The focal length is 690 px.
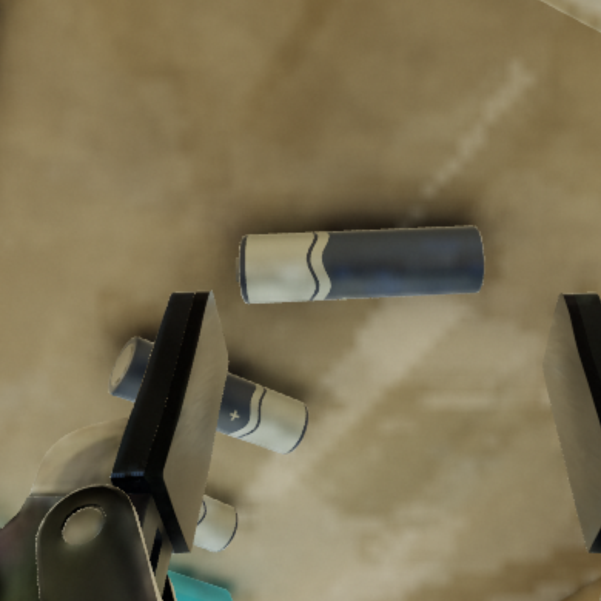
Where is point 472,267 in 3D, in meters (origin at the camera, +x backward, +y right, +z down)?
(-0.134, 0.034, -0.007)

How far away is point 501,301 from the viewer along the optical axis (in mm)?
160

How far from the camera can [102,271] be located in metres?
0.153

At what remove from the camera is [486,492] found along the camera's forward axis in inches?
9.04

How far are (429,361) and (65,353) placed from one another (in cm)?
8.9

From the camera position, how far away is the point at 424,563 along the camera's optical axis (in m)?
0.270

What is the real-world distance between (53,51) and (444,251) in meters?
0.078

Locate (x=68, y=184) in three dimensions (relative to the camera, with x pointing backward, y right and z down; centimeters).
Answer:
(-13.5, -4.4, -2.3)

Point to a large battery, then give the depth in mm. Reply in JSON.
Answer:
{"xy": [333, 262], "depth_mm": 135}

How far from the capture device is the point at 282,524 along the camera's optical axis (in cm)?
24.3

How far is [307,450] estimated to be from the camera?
0.682 feet

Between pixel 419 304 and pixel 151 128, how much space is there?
0.073 m

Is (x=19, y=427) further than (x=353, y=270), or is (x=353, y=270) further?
(x=19, y=427)

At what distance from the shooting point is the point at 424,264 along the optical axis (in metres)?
0.134

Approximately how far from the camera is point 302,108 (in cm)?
12.2

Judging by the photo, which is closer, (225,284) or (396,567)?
(225,284)

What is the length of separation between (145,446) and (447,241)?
0.069 m

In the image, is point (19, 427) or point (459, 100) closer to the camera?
point (459, 100)
